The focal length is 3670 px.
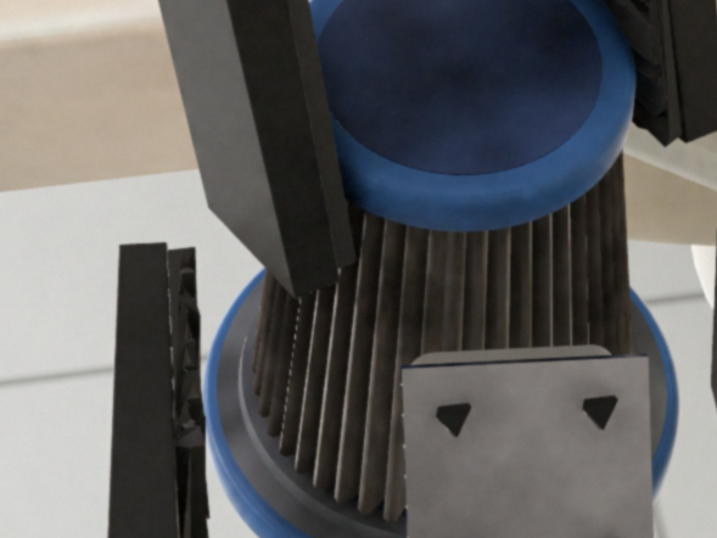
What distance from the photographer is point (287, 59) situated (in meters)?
0.457

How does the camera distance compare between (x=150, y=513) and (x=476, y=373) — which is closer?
(x=476, y=373)

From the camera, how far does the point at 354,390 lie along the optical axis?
504 millimetres

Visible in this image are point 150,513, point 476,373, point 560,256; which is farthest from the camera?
point 560,256

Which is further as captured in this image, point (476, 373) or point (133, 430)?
point (133, 430)

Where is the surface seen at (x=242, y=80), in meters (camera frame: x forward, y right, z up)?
(0.457, -0.014, 0.023)

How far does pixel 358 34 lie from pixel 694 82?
1.77 inches

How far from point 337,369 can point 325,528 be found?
0.029 meters

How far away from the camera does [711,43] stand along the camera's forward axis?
19.10 inches

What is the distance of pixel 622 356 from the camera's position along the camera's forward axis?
40.2cm

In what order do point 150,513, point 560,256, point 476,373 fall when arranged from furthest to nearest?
point 560,256 → point 150,513 → point 476,373

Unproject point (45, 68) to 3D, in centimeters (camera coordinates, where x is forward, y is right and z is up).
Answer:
(74.4, -6.3, 4.1)

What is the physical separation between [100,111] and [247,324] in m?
0.220

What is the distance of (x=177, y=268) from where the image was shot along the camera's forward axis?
0.492 metres

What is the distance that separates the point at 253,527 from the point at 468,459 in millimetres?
131

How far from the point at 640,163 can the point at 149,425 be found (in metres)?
0.475

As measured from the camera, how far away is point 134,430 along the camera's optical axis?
461 mm

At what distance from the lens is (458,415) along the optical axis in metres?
0.399

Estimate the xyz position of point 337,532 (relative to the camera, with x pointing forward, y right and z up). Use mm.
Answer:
(521, -3, -37)

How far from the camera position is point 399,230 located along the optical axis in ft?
1.577

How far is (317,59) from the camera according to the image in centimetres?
46.0
